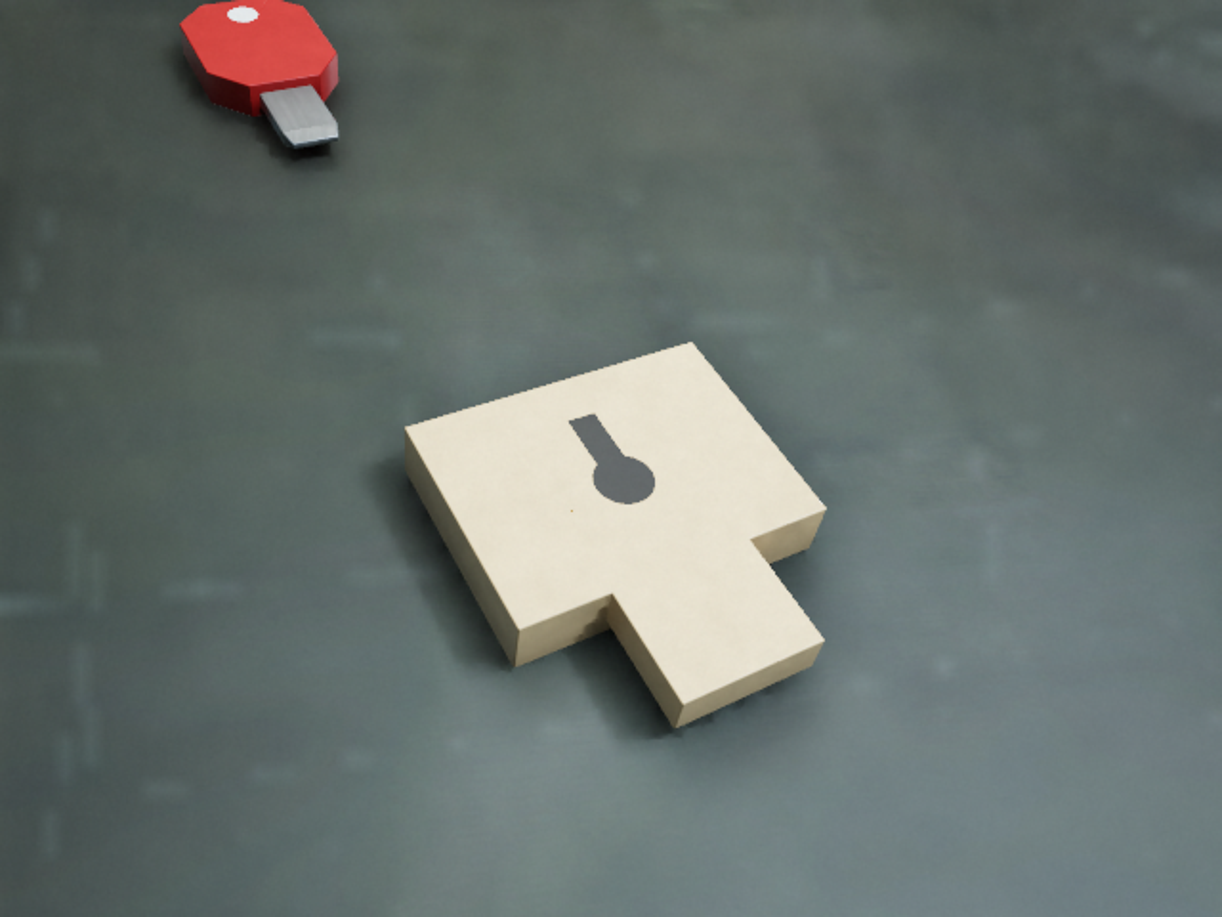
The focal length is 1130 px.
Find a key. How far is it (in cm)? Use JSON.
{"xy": [268, 69], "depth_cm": 22.0}
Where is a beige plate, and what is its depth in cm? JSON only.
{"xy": [636, 461], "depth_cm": 16.2}
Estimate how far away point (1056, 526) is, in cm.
17.7
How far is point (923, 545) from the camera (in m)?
0.17
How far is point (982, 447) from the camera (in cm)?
18.7
